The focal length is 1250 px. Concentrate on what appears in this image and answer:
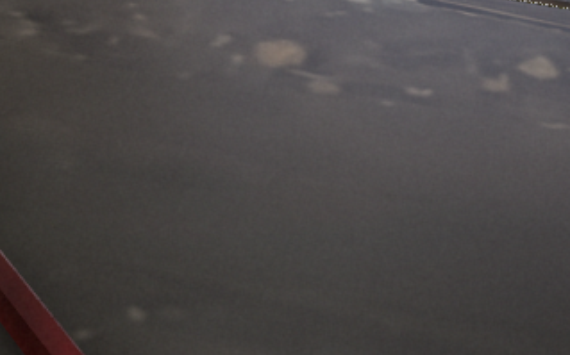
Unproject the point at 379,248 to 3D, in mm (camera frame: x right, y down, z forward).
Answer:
(19, 14, 244)

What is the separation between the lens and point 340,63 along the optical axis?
1.009 feet

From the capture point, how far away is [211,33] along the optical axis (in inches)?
12.46

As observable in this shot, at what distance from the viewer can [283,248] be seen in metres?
0.243

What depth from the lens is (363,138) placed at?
10.96 inches

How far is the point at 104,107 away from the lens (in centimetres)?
28.2

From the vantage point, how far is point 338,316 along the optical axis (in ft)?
0.745

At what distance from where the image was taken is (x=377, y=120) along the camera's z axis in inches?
11.24

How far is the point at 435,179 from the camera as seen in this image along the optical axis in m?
0.266

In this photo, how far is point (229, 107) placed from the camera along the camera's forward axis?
286 millimetres
